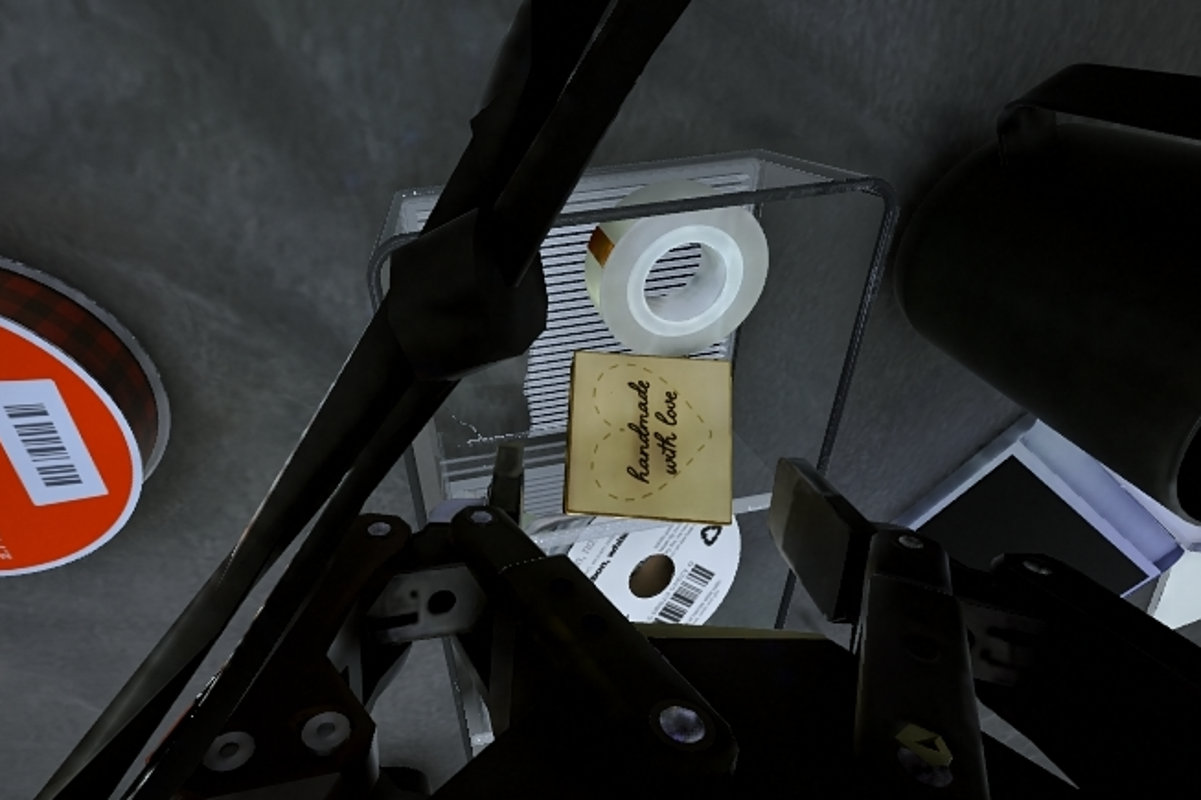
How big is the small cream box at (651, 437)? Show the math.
Real size ~ 5.2 cm
Edges: (646, 520), (656, 355)
Apparent size = sqrt((656 - 646)**2 + (520 - 355)**2) = 165 px
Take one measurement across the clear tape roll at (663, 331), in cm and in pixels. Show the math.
Real size ~ 5.5 cm
Edges: (588, 296), (766, 273)
Apparent size = sqrt((766 - 588)**2 + (296 - 273)**2) = 179 px
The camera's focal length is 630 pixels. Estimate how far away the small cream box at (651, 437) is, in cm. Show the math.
Depth = focal length * real size / apparent size = 630 * 5.2 / 165 = 19.9 cm
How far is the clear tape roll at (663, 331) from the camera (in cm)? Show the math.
Depth = focal length * real size / apparent size = 630 * 5.5 / 179 = 19.4 cm
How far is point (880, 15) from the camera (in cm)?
18.0
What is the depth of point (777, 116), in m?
0.187
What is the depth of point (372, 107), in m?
0.170
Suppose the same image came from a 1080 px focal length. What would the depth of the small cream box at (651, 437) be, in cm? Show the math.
Depth = focal length * real size / apparent size = 1080 * 5.2 / 165 = 34.0 cm
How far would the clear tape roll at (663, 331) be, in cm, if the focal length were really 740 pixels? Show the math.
Depth = focal length * real size / apparent size = 740 * 5.5 / 179 = 22.7 cm
